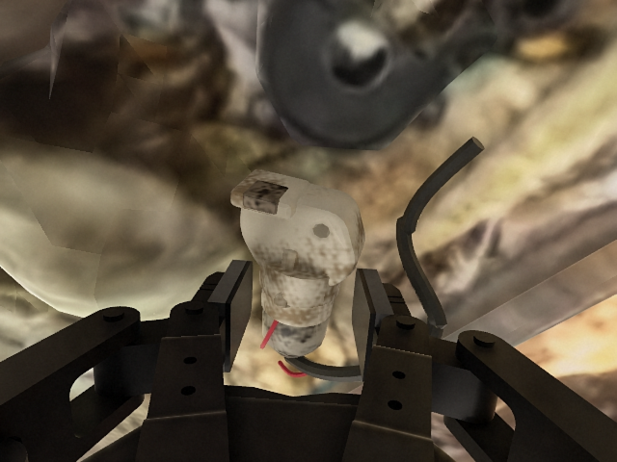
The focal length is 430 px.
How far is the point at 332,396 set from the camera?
0.086 m

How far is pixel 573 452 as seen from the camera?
76 millimetres

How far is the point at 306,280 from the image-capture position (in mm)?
151

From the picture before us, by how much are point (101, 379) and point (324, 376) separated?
86 mm

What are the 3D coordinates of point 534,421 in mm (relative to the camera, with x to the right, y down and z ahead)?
(44, 37, 84)

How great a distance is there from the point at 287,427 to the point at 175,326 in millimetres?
41

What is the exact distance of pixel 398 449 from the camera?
61mm

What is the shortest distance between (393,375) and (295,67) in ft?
0.280

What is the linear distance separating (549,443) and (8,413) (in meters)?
0.098

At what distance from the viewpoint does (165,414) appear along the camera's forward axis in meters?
0.068

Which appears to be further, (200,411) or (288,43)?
(288,43)

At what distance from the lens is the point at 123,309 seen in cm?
10.7

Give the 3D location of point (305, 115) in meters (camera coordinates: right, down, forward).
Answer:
(-0.001, -0.034, 0.129)

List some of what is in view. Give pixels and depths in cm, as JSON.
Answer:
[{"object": "dirty off-white component", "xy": [285, 237], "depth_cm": 15.1}]

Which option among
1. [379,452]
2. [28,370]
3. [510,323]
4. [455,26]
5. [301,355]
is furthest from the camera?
[301,355]

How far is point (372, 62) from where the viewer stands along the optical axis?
128 millimetres

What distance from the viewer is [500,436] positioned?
0.102 m
